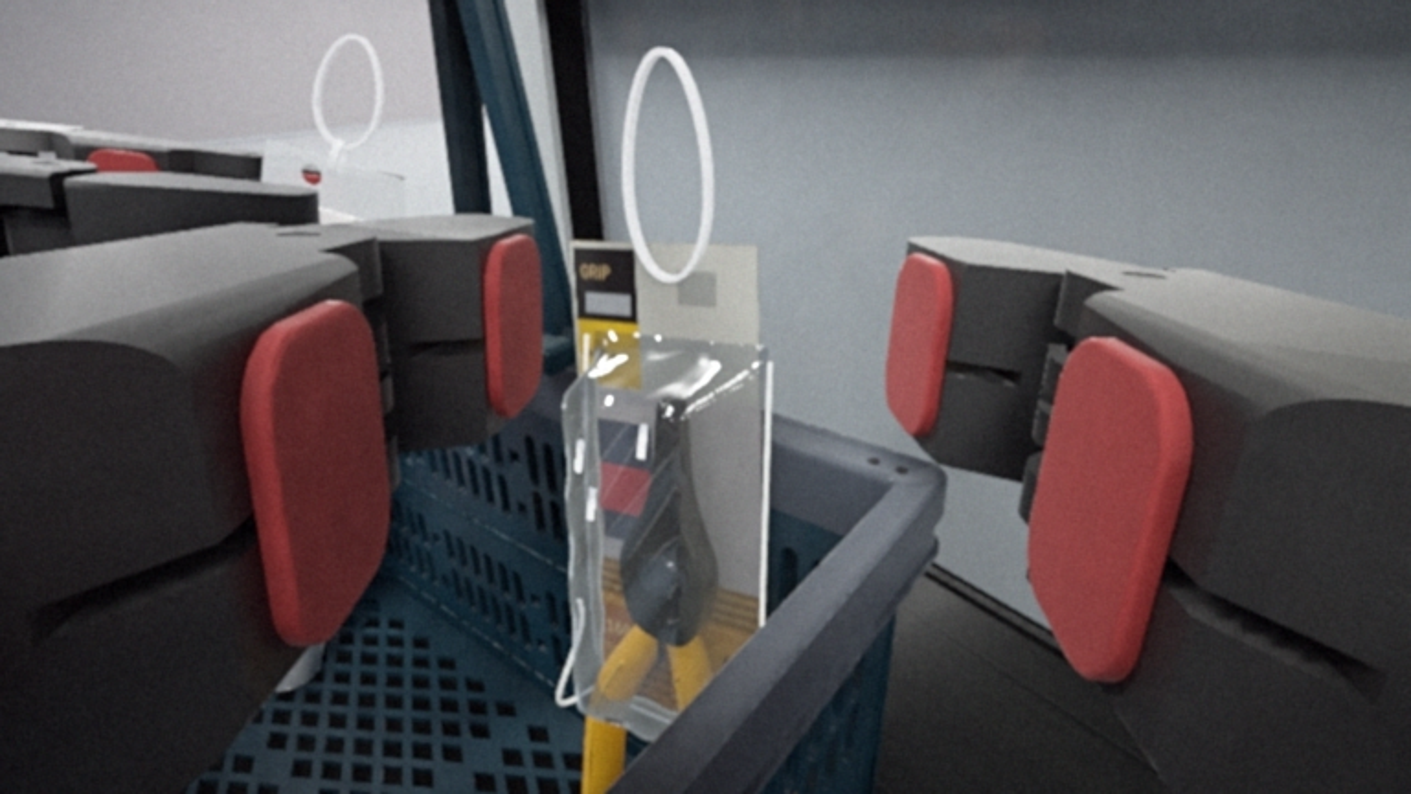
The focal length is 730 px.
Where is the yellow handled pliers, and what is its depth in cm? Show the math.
Pixel: (640, 521)
Endpoints: (562, 419), (769, 423)
Size in pixels = sqrt((769 - 562)^2 + (423 - 419)^2) = 207 px
True size ≈ 4.7 cm
Distance from the camera = focal length * true size / size in pixels = 730 * 4.7 / 207 = 16.6 cm
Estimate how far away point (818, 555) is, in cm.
17.7
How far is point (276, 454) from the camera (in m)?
0.066
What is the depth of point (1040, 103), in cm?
25.0
